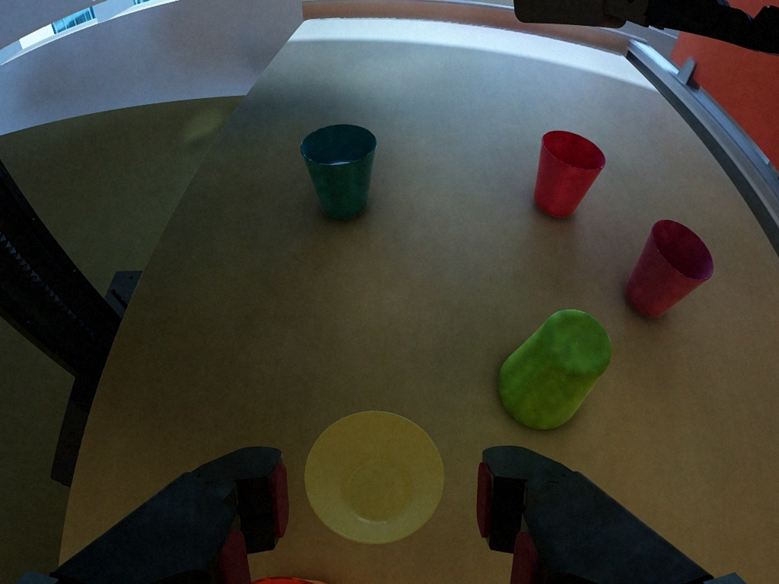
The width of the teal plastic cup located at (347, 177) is 66 millimetres.
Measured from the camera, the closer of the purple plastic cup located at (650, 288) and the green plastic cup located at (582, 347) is the green plastic cup.
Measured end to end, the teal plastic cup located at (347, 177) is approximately 101 millimetres.
